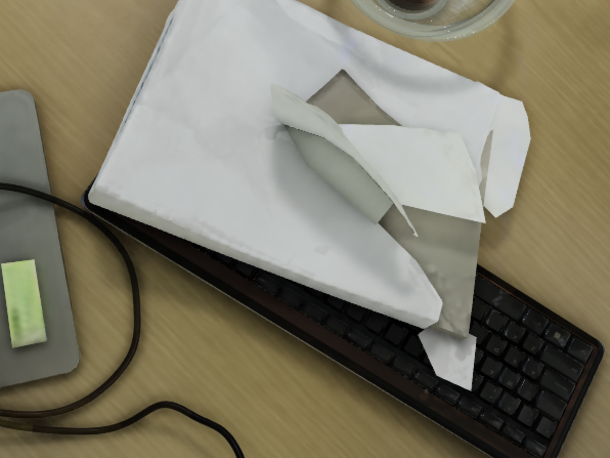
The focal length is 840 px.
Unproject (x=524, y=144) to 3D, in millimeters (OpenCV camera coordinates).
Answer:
(197, -75, 738)

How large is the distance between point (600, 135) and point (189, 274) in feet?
1.315

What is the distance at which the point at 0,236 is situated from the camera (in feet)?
2.290

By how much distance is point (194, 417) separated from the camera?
0.663 metres

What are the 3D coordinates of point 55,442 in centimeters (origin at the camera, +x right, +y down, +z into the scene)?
(-19.6, 16.8, 68.2)

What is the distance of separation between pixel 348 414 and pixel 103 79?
354mm

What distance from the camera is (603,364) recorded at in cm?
73.5

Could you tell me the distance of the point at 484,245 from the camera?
744 millimetres

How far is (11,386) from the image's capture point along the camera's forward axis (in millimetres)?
686

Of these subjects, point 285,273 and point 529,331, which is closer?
point 285,273

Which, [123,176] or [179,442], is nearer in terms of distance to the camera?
[123,176]

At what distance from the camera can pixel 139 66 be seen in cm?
74.3

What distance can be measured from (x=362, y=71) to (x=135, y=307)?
27.7 cm

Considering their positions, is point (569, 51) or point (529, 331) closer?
point (529, 331)

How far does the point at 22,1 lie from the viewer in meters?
0.743

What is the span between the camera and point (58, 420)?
68.5 cm

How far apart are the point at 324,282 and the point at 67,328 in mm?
211
